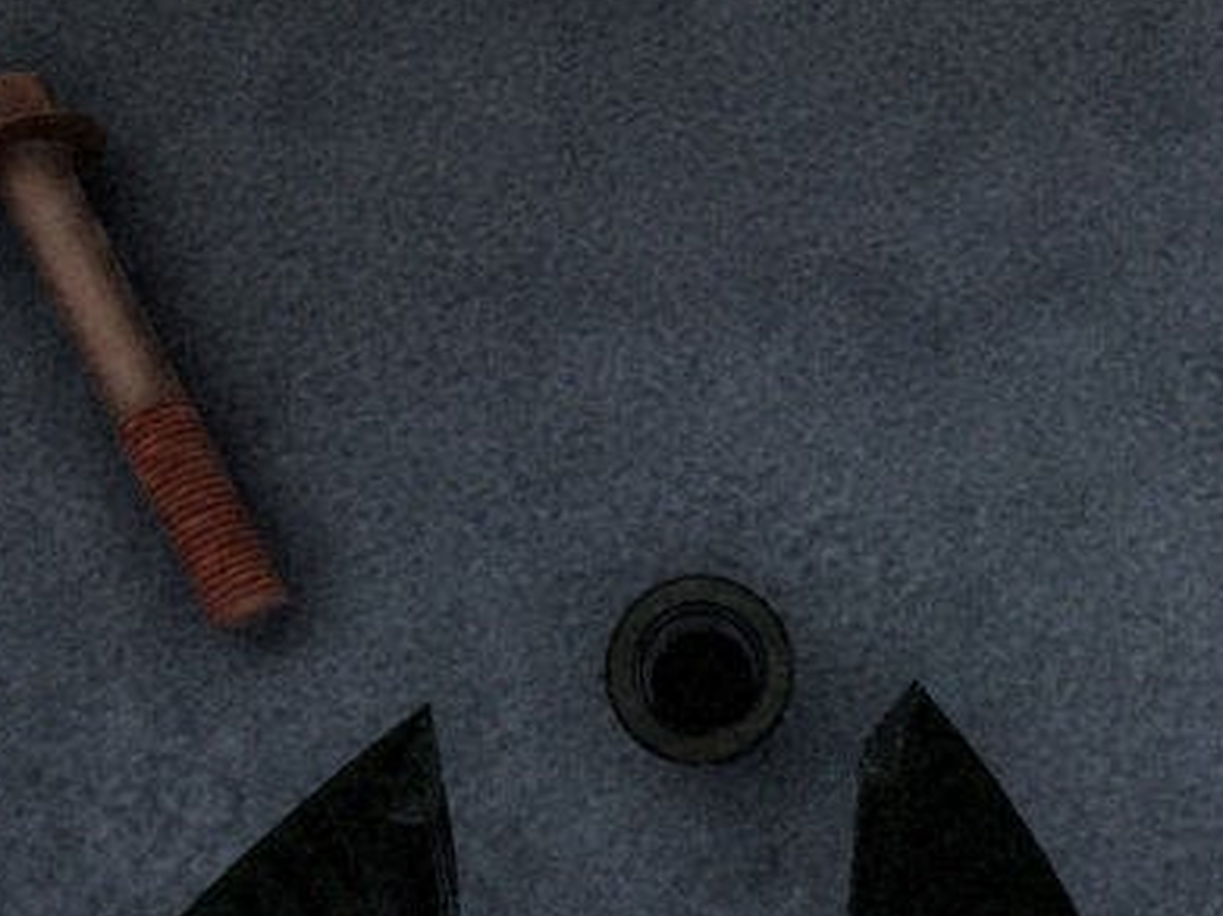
How wide is the black sleeve, so I know how far to open the claw? No need to be exact. Spell it out. -> Two centimetres
How far off is the black sleeve from whoever took this picture? No need to be exact. Spell it out. -> Twelve centimetres
